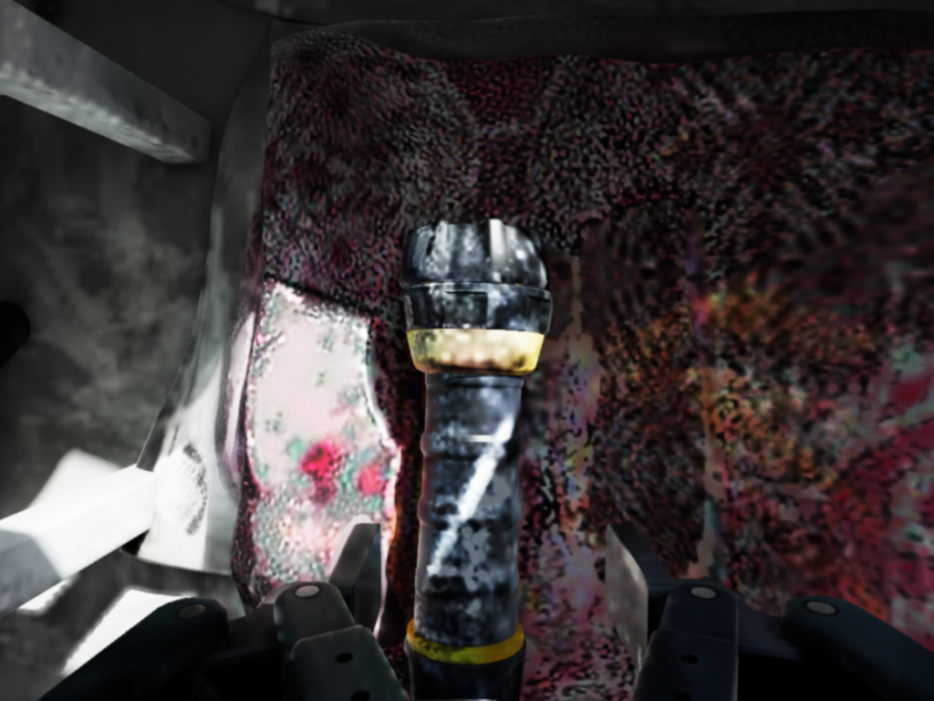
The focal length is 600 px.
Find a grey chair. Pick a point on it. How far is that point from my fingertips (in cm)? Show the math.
Where the fingertips would meet: pixel (493, 552), depth ~ 16.1 cm
Grey chair: pixel (114, 108), depth ~ 31.3 cm
Ahead = object depth - fingertip depth = 31.3 - 16.1 = 15.2 cm
Right of the fingertips ~ -19.1 cm
Down from the fingertips ~ -18.1 cm
Distance = sqrt(ahead**2 + right**2 + down**2) = sqrt(15.2**2 + (-19.1)**2 + (-18.1)**2) = 30.4 cm
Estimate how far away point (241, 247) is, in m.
0.327
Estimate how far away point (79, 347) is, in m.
0.420
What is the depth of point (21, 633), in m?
0.377
